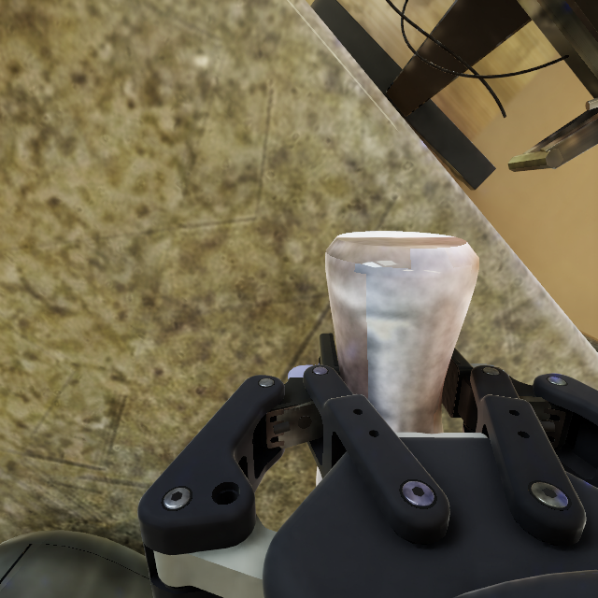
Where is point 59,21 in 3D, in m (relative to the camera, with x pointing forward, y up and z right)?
(0.176, 0.139, -0.120)

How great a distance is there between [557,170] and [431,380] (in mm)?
1200

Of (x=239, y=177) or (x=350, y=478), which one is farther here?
(x=239, y=177)

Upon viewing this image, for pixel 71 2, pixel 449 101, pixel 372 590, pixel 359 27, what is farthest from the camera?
pixel 449 101

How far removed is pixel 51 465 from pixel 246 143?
26.4 cm

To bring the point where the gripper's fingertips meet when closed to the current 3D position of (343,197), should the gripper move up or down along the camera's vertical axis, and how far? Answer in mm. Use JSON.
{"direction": "up", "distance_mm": 81}

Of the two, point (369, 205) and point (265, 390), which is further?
point (369, 205)

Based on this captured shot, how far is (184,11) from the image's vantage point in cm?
17.4

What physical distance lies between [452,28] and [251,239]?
0.51 metres

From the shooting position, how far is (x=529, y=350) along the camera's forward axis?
22.1 cm

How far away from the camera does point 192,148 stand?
19.2 cm

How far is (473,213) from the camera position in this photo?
199mm

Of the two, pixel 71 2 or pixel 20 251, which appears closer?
pixel 71 2

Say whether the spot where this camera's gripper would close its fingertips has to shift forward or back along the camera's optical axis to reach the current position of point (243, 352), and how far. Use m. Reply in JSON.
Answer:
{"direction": "forward", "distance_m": 0.057}

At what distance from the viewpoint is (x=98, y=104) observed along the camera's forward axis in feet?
0.61

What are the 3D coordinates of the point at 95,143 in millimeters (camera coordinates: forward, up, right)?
(192, 85, -111)

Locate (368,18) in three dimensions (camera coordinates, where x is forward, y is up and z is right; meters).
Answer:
(0.915, 0.730, 0.181)

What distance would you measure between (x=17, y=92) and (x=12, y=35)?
0.03 metres

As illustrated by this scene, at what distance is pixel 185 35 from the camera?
0.18 metres

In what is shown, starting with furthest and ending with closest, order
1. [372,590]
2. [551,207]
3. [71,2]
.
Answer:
[551,207], [71,2], [372,590]

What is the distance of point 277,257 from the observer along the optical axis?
0.21m

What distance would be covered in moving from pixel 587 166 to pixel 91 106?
1270 millimetres

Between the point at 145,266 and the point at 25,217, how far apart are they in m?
0.07

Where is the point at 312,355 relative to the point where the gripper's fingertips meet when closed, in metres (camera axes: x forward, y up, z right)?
(0.056, -0.012, -0.029)

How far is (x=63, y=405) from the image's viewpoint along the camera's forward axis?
0.24 meters

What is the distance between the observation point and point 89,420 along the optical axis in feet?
0.80

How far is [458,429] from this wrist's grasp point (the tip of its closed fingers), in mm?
118
